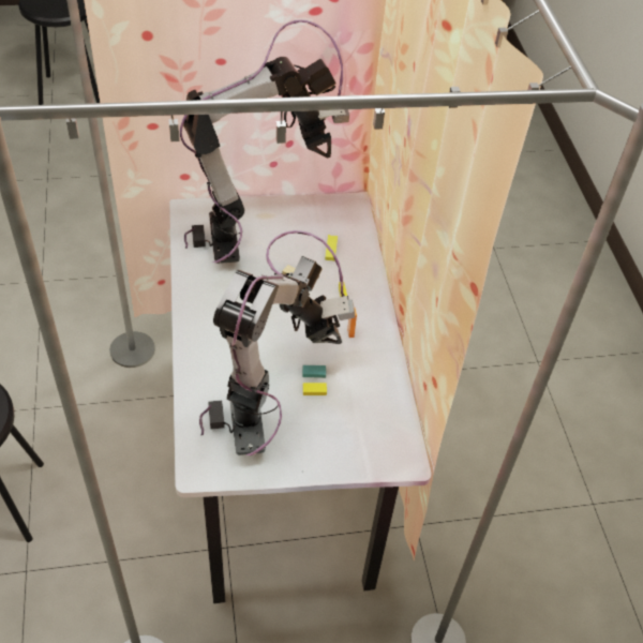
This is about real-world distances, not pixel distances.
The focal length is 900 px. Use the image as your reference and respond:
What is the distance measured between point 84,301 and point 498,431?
1.602 m

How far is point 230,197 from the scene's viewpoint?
2.394 meters

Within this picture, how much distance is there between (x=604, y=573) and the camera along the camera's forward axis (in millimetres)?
2772

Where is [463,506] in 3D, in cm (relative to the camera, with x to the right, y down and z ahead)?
(46.1, 60.1, 290.4)

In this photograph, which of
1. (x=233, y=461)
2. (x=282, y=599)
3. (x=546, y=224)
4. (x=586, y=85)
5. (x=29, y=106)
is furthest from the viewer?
(x=546, y=224)

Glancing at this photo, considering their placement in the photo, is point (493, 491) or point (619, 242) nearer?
point (493, 491)

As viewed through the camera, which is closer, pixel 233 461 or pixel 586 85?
pixel 586 85

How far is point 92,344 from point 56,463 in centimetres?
50.6

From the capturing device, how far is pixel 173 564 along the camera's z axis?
2721 mm

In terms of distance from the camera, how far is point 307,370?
2.270m

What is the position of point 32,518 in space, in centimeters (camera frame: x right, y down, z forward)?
(-90.0, 61.3, 279.9)

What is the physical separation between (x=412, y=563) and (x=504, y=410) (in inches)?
27.30

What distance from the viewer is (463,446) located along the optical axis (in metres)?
3.057

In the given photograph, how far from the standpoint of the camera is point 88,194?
3.790m

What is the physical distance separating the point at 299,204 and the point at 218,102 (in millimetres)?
1524

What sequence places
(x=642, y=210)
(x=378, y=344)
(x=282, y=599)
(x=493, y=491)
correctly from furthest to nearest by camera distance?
(x=642, y=210) > (x=282, y=599) > (x=378, y=344) > (x=493, y=491)

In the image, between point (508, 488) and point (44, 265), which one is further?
point (44, 265)

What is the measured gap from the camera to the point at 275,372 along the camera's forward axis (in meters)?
2.279

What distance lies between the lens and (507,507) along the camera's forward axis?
291.0 centimetres

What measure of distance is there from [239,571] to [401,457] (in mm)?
852

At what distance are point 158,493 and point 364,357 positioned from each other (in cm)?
95.9

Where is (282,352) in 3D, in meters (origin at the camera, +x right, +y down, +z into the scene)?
(-0.101, 0.079, 2.323)

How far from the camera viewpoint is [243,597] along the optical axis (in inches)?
104.83
